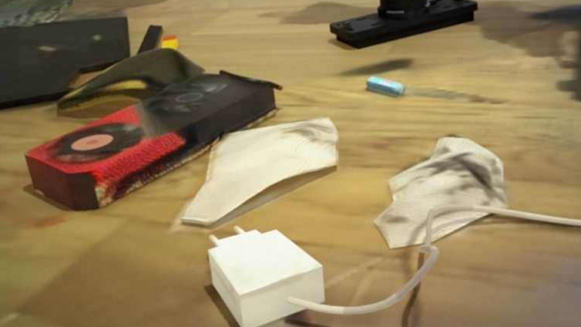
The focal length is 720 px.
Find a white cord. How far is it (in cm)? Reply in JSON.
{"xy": [298, 303], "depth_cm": 41.5}
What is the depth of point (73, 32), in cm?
119.2
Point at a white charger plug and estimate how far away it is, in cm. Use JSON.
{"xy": [243, 274], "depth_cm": 42.9}
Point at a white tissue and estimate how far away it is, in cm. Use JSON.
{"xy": [233, 156], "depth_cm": 62.0}
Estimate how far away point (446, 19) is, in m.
0.968
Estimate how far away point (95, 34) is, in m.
1.161
